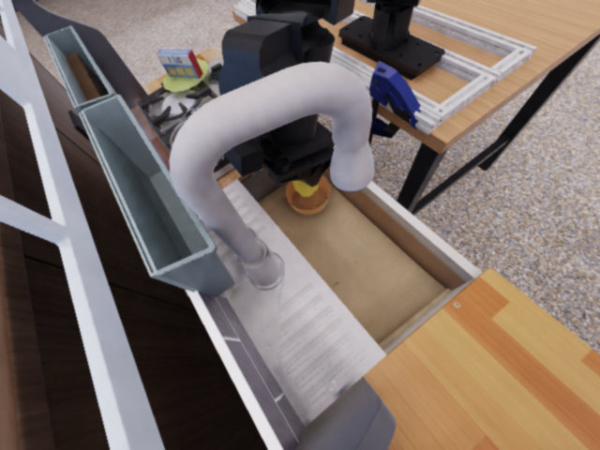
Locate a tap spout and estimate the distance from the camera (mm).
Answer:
[339, 92], 139 mm

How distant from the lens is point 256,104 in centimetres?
12.6

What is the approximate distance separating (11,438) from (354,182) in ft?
0.969

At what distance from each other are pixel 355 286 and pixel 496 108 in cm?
35.9

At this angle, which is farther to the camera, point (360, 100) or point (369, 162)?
point (369, 162)

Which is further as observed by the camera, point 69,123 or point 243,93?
point 69,123

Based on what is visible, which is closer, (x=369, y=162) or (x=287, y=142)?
(x=369, y=162)

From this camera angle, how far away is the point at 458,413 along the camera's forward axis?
0.860 feet

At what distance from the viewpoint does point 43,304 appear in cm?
24.6

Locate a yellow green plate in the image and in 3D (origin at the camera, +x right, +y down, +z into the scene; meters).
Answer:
(184, 84), at (-0.233, -0.278, 0.490)

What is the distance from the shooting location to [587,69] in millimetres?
1155

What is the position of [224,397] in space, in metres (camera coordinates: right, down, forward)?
(-0.150, 0.332, 0.486)

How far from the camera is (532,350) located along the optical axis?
0.923 ft

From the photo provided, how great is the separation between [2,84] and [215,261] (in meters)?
0.185

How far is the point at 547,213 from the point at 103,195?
1291 mm

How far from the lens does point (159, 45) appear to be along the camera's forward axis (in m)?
1.667

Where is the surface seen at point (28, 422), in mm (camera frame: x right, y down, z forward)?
(-190, 137, 162)

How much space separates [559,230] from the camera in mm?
873

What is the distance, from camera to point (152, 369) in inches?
13.41
